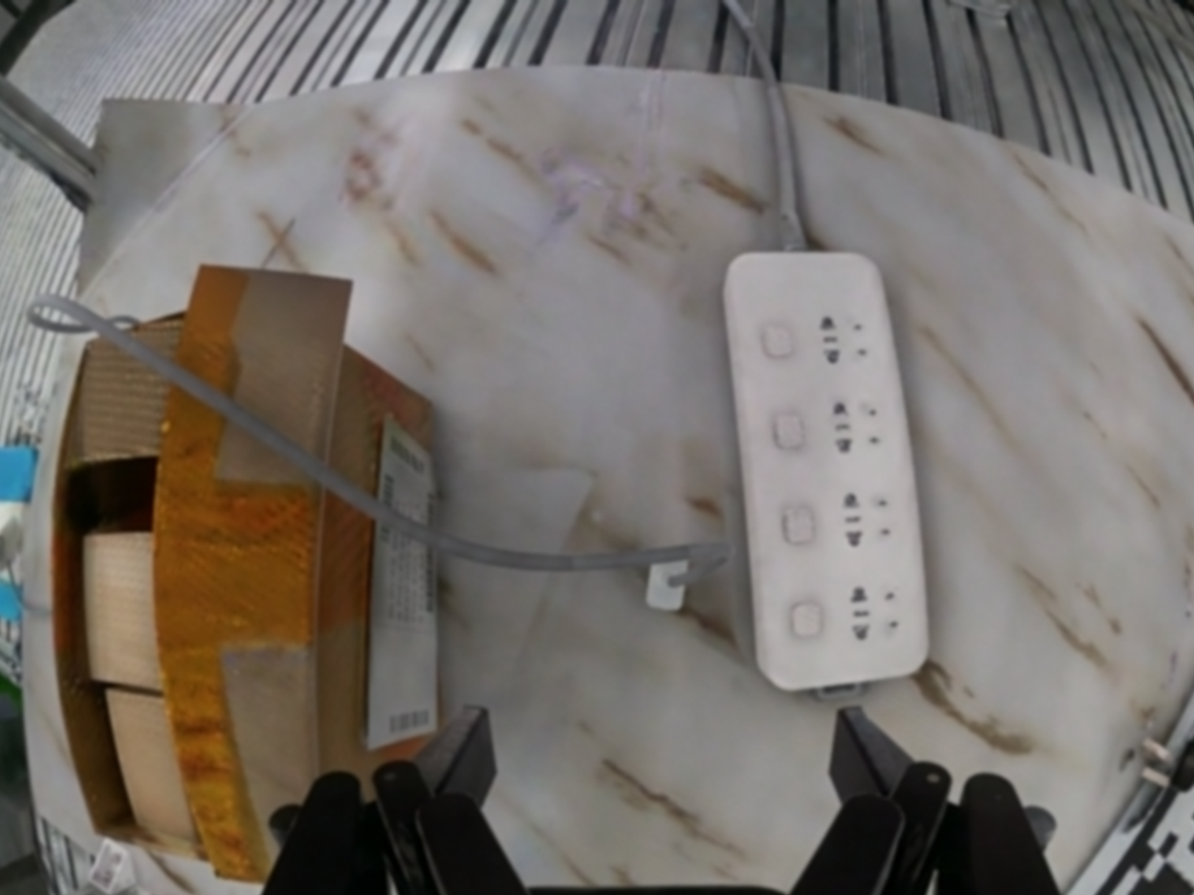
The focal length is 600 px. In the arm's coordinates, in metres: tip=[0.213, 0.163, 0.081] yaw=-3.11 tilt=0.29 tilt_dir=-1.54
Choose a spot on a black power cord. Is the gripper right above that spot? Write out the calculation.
Black power cord: at (1181, 775)
Going straight down, the gripper lands at: (664, 656)
Error right in the picture ~ 0.292 m
Error up in the picture ~ -0.085 m
Picture right, in the arm's axes = (cos(yaw), sin(yaw)) = (cos(-3.11), sin(-3.11)) = (-1.000, -0.032)
Picture up, in the arm's axes = (-sin(yaw), cos(yaw)) = (0.032, -1.000)
Move = error right * picture right + error up * picture up = 0.292 * (-1.000, -0.032) + (-0.085) * (0.032, -1.000) = (-0.295, 0.076) m
Target = tip + move = (0.213, 0.163) + (-0.295, 0.076) = (-0.082, 0.239) m
Length of the move = sqrt((-0.295)**2 + 0.076**2) = 0.305 m
Lined up (within 0.02 m)? 0.305 >= 0.02, so no
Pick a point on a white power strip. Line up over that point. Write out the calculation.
White power strip: at (859, 476)
Going straight down, the gripper lands at: (664, 656)
Error right in the picture ~ 0.087 m
Error up in the picture ~ 0.081 m
Picture right, in the arm's axes = (cos(yaw), sin(yaw)) = (cos(-3.11), sin(-3.11)) = (-1.000, -0.032)
Picture up, in the arm's axes = (-sin(yaw), cos(yaw)) = (0.032, -1.000)
Move = error right * picture right + error up * picture up = 0.087 * (-1.000, -0.032) + 0.081 * (0.032, -1.000) = (-0.084, -0.084) m
Target = tip + move = (0.213, 0.163) + (-0.084, -0.084) = (0.129, 0.079) m
Length of the move = sqrt((-0.084)**2 + (-0.084)**2) = 0.119 m
Already lined up (within 0.02 m)? 0.119 >= 0.02, so no
